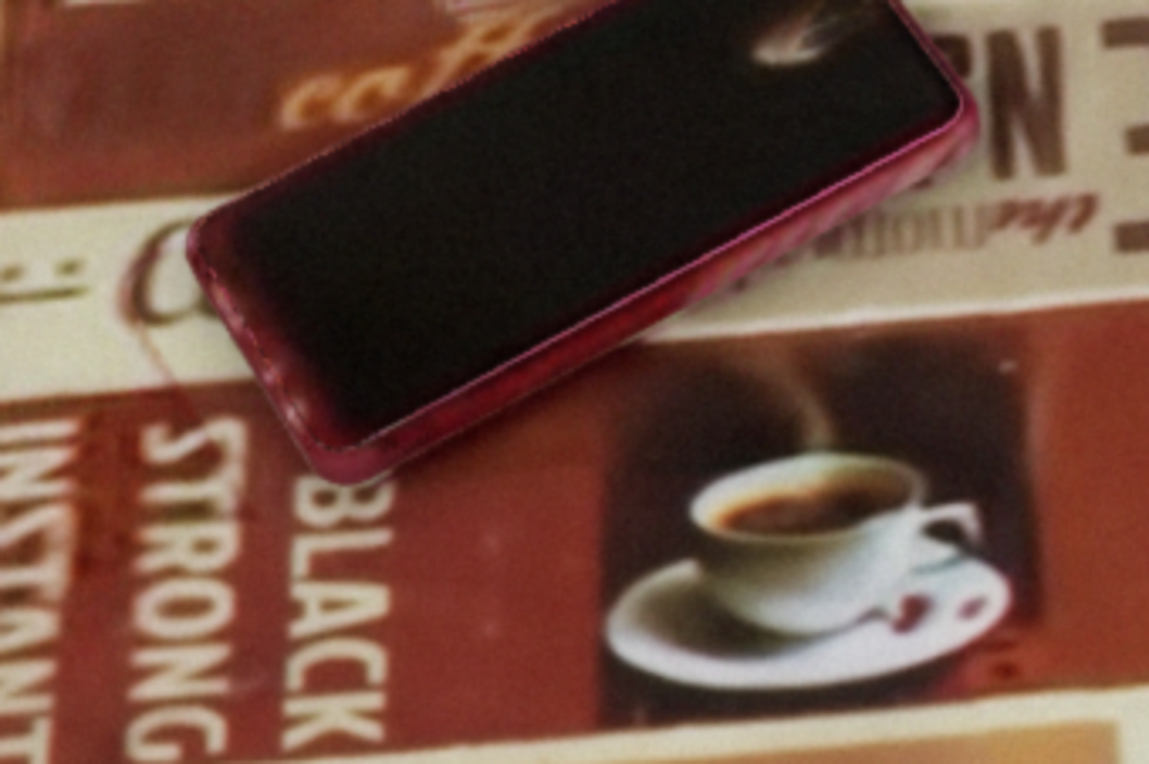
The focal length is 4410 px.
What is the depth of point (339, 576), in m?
0.909
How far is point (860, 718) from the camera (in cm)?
87.9
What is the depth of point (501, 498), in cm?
91.5
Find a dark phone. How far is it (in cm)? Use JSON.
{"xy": [643, 207], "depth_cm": 93.3}
